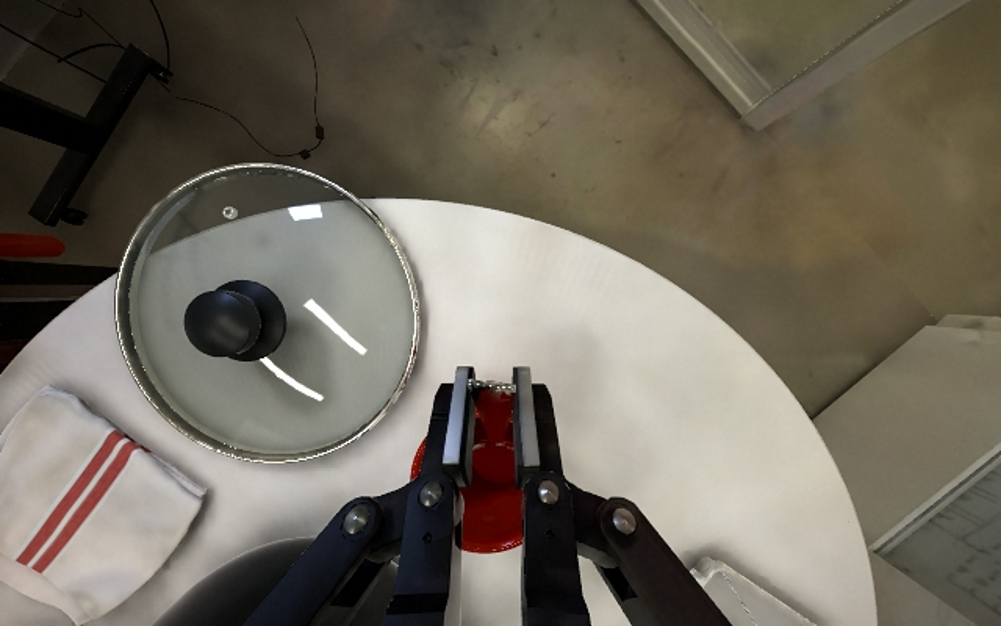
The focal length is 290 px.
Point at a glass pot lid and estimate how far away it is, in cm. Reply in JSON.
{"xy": [288, 323], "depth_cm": 22.1}
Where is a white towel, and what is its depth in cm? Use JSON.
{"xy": [63, 512], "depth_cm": 25.0}
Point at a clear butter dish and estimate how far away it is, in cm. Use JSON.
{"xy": [699, 575], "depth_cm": 25.0}
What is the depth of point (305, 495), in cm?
26.3
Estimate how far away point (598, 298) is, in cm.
25.1
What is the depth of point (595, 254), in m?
0.25
